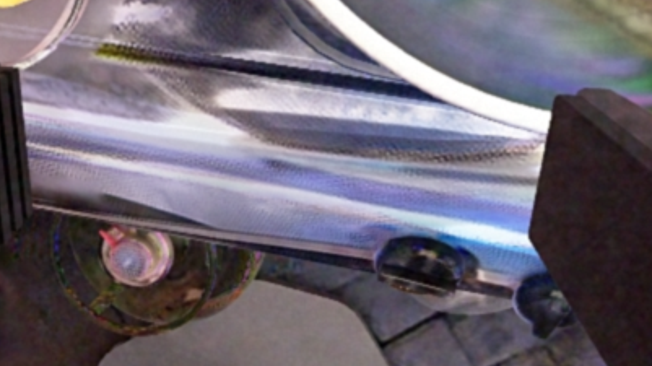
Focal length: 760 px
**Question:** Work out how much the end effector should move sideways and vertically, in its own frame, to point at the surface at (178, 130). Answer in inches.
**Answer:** 2.2 inches to the left and 2.5 inches down

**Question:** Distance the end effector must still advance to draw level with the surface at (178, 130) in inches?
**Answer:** 8.6 inches

